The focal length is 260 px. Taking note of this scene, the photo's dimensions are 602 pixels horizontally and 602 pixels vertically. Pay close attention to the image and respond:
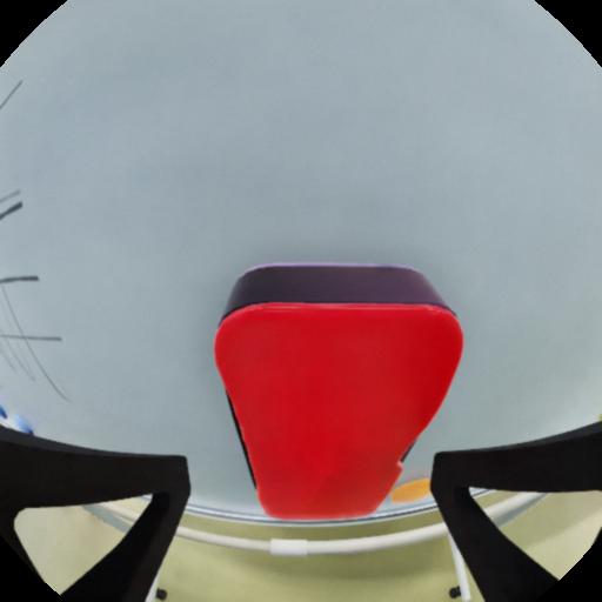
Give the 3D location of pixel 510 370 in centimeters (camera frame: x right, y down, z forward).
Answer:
(8.0, 2.7, 7.6)

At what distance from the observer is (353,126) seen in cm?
4.5

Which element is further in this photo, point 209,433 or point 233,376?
point 209,433

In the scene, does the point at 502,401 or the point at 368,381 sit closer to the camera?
the point at 368,381

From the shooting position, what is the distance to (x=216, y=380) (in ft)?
0.249

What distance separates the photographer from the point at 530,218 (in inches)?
1.99

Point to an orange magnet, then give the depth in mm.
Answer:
(410, 494), 108 mm

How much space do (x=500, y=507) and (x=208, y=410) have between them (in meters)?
0.521

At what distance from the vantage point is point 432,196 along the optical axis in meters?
0.051

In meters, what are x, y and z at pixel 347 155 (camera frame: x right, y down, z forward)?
(0.010, -0.030, 0.048)

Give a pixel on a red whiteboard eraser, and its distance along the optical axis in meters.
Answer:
[314, 355], 0.043 meters

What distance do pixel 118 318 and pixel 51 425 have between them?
0.154 m

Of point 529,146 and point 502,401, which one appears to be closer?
point 529,146

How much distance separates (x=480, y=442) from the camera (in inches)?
3.88

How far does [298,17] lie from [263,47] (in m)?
0.011

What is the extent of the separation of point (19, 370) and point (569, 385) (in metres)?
0.316

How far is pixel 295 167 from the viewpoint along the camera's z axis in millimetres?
49

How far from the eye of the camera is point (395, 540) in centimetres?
25.8

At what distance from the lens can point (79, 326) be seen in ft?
0.226
